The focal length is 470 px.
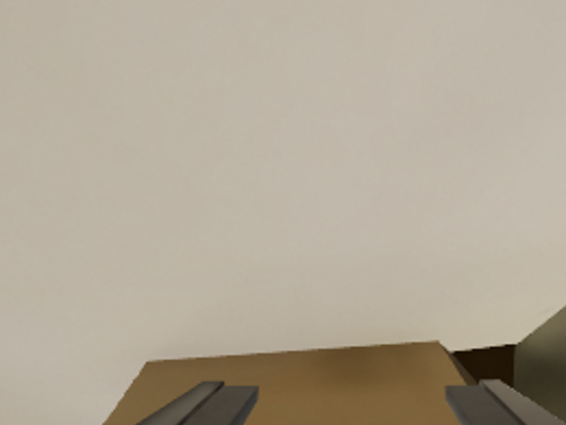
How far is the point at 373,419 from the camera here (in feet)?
0.529

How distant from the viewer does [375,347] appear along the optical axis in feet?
0.710

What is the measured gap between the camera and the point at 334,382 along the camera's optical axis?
0.619ft

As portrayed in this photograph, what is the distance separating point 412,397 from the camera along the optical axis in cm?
17.2

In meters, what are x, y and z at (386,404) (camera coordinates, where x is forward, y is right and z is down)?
(0.170, 0.041, 0.081)

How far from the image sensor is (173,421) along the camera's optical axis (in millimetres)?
79

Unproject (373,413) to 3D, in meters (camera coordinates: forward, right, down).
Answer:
(0.165, 0.035, 0.081)

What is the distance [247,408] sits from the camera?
0.091m

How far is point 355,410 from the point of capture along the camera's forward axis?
6.60 inches

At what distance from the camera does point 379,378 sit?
18.9 centimetres

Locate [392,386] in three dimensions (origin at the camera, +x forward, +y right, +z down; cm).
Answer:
(18.1, 4.7, 7.9)

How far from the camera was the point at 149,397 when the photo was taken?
19.0cm
